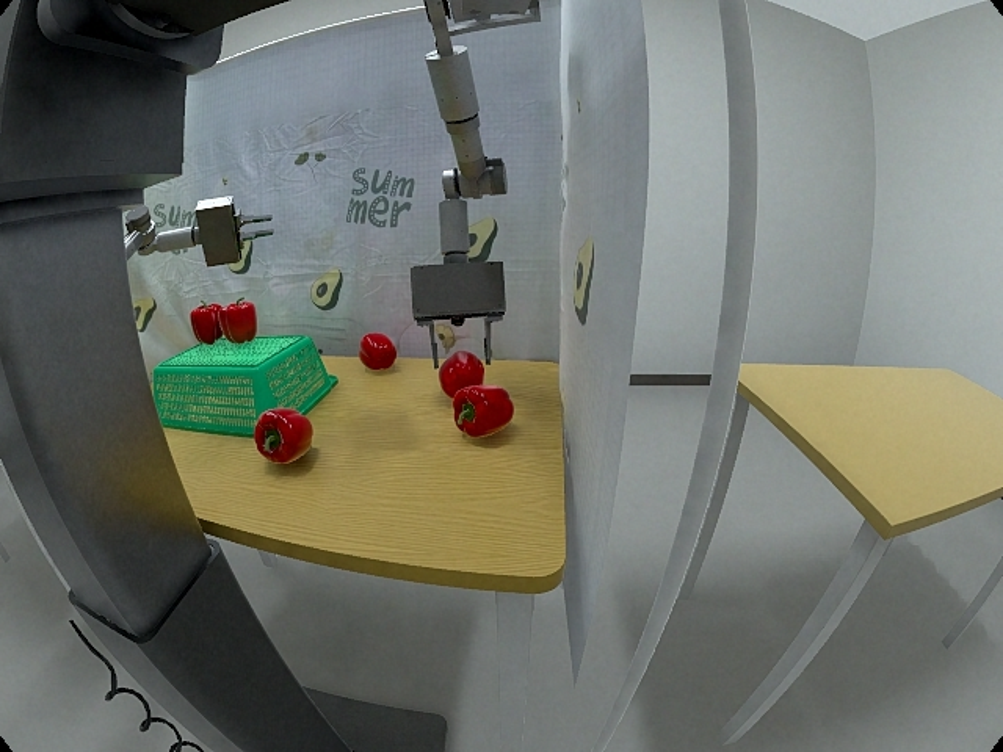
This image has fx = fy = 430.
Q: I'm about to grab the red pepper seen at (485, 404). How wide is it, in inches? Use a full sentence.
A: The span of the red pepper seen at (485, 404) from edge to edge is 3.3 in.
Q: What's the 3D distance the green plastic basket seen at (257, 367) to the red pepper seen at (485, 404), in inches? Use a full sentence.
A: The green plastic basket seen at (257, 367) and the red pepper seen at (485, 404) are 14.2 in apart.
